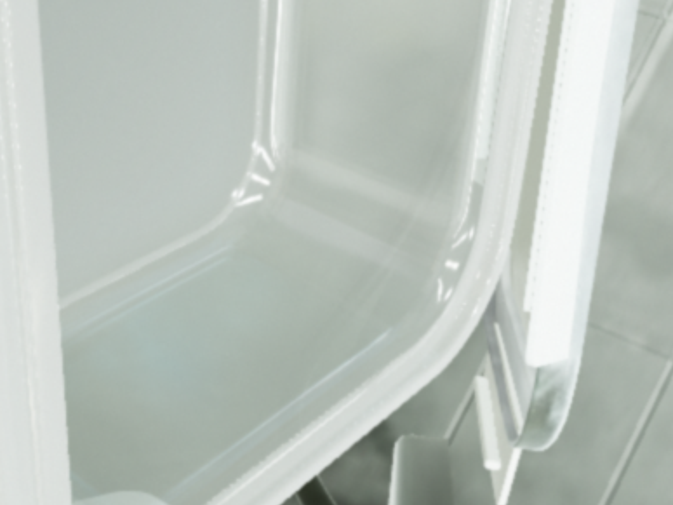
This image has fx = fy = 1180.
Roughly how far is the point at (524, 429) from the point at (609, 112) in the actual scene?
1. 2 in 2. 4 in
1.
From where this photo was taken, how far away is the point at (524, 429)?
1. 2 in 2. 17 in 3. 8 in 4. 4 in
3.
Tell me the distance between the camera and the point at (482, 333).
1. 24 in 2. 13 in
2.
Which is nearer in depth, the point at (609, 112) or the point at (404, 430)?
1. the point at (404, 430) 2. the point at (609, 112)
2.
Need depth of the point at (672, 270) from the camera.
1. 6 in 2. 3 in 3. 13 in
3.
